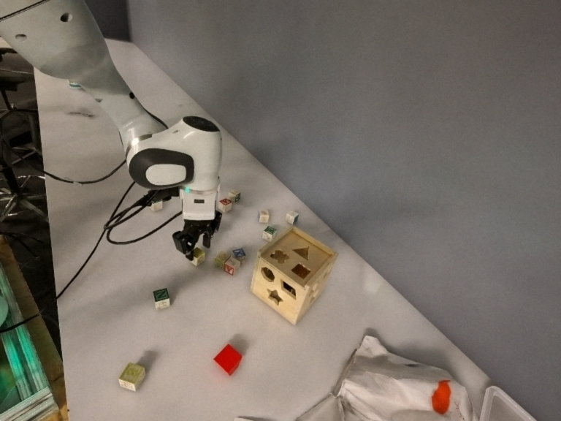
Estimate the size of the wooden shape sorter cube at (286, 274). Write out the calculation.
Real size ≈ 19.7 cm
Opposite edges: (265, 302), (315, 239)
Size in pixels = √((315 − 265)² + (302 − 239)²) = 80 px
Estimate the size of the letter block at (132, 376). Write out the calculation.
Real size ≈ 4.0 cm
Opposite edges: (123, 371), (141, 382)
Size in pixels = √((141 − 123)² + (382 − 371)²) = 21 px
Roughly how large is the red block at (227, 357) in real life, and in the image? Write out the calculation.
Real size ≈ 4.6 cm
Opposite edges: (220, 350), (237, 367)
Size in pixels = √((237 − 220)² + (367 − 350)²) = 24 px
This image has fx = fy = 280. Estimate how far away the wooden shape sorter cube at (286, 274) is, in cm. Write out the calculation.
Depth = focal length × real size ÷ size in pixels = 280 × 19.7 ÷ 80 = 69.0 cm
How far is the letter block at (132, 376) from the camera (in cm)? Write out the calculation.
Depth = focal length × real size ÷ size in pixels = 280 × 4.0 ÷ 21 = 53.3 cm
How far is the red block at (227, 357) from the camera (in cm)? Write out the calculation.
Depth = focal length × real size ÷ size in pixels = 280 × 4.6 ÷ 24 = 53.7 cm
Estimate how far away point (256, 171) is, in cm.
120.7
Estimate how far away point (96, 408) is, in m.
0.476
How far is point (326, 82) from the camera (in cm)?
86.2
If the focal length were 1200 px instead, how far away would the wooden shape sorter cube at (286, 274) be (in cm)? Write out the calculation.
Depth = focal length × real size ÷ size in pixels = 1200 × 19.7 ÷ 80 = 295.5 cm
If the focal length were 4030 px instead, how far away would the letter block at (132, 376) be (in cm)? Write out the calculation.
Depth = focal length × real size ÷ size in pixels = 4030 × 4.0 ÷ 21 = 767.6 cm
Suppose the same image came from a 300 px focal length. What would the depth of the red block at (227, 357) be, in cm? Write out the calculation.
Depth = focal length × real size ÷ size in pixels = 300 × 4.6 ÷ 24 = 57.5 cm
